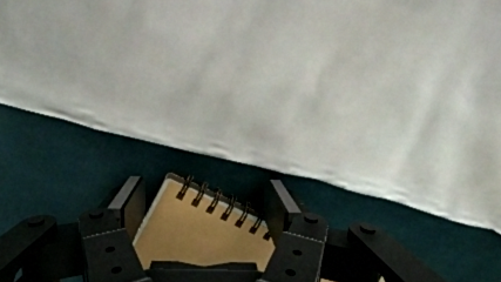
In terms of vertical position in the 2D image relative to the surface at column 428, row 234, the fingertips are further up.
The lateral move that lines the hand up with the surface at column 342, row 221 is 8 cm right.
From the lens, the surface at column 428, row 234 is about 17 cm away.
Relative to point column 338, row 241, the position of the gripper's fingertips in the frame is higher.
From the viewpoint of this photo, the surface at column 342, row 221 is 16 cm away.
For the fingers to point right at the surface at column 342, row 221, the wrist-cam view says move down.
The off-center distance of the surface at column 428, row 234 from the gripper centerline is 13 cm right.
